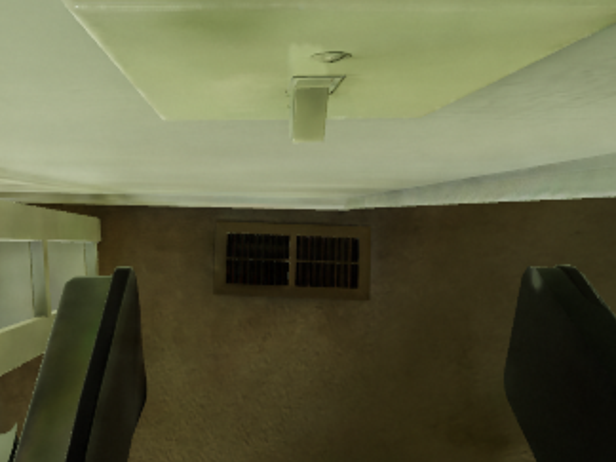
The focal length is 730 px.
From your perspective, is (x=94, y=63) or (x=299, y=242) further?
(x=299, y=242)

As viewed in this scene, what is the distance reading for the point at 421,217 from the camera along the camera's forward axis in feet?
4.455

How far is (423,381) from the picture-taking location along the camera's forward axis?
1.362 meters

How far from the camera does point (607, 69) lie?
0.163m

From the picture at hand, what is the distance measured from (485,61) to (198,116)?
9.2 cm

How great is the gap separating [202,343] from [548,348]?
126.9 cm

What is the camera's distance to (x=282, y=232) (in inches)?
52.43

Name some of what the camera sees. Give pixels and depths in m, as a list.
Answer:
- light switch toggle (308,128): 0.156 m

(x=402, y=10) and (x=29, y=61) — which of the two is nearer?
(x=402, y=10)

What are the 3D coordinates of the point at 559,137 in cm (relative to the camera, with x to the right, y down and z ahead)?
(9.9, -3.8, 29.7)

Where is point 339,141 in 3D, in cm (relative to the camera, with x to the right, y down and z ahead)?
(1.4, -4.0, 32.2)

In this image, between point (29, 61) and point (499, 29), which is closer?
point (499, 29)

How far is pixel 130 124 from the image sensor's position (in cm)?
26.8

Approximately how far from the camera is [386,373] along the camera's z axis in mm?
1357

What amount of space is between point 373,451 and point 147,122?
3.899ft

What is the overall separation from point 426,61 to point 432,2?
36 mm

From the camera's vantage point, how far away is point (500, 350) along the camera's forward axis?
1.373 metres

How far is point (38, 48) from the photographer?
14.3cm
